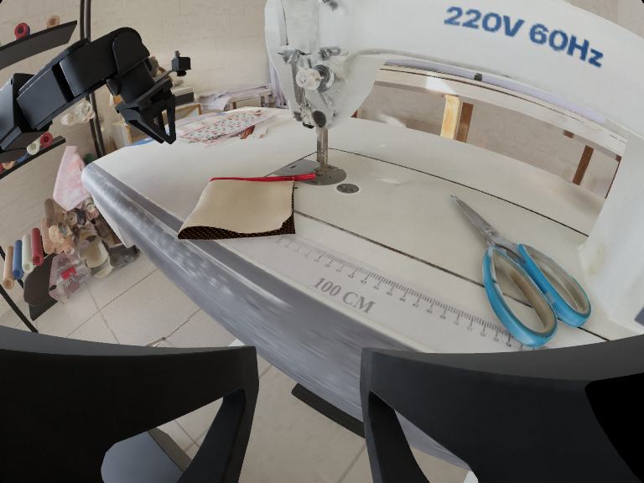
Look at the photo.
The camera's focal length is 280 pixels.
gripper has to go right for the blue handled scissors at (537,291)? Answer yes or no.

Yes.

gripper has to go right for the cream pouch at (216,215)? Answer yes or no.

No.

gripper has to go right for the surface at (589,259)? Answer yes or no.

Yes.

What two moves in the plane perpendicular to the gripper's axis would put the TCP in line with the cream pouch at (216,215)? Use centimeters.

Left: 9.3 centimeters, then up: 5.4 centimeters.

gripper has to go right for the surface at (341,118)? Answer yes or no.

Yes.

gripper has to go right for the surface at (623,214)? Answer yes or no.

Yes.

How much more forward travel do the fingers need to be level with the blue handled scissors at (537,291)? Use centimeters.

8.4 centimeters.

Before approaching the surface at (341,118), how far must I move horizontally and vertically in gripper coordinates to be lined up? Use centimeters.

Right: 2.5 centimeters, then up: 15.9 centimeters.

